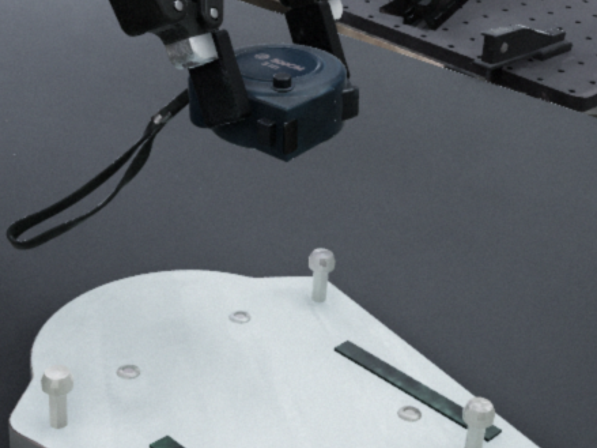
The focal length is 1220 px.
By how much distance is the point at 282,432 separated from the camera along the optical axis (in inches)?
20.50

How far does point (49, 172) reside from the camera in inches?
30.50

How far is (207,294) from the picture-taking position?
2.015 ft

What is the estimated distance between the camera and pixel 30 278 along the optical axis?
66.1cm

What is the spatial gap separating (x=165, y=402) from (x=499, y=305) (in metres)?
0.216

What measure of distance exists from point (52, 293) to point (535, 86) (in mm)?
473

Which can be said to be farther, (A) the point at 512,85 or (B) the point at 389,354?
(A) the point at 512,85

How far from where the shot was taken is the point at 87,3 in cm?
107.1

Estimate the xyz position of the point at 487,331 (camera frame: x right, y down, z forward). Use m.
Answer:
(0.099, 0.056, 0.642)

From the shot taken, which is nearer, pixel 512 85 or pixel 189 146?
pixel 189 146

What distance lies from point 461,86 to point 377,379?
0.441m

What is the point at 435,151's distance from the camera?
840 mm

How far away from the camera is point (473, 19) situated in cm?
108.9

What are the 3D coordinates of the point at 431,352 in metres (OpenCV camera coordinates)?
(0.068, 0.065, 0.622)

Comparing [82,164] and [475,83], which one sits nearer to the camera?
[82,164]

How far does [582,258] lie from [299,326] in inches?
8.29

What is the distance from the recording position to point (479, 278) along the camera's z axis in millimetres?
691

